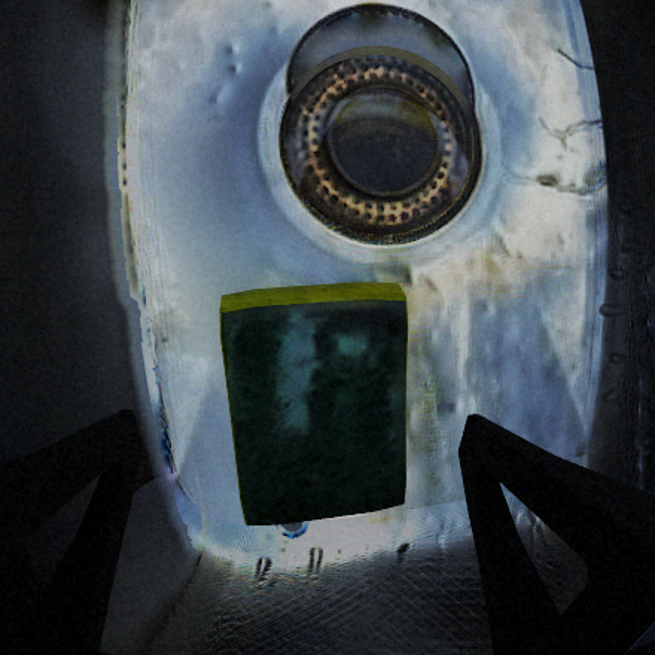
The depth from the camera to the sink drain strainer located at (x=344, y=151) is 188 mm.
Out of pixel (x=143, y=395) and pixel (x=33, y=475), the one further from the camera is pixel (x=143, y=395).
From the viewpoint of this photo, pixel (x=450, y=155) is 195 mm away.
